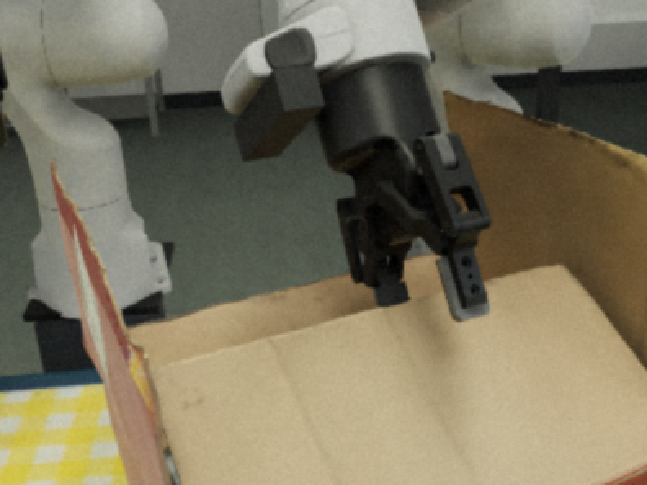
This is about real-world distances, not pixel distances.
The spot at x=294, y=314 and the spot at x=177, y=415 are 24cm apart.
The spot at x=419, y=446 sits 52cm from the camera.
When the spot at x=294, y=314 and the spot at x=502, y=427 are compared by camera distance, the farther is the spot at x=294, y=314.
The camera is separated from the spot at x=98, y=72 by 101cm.
Weighing the spot at x=569, y=144 against the spot at x=177, y=415 for camera distance, the nearer is the spot at x=177, y=415.
The estimated depth of the spot at x=381, y=154 from the camera is 54cm.
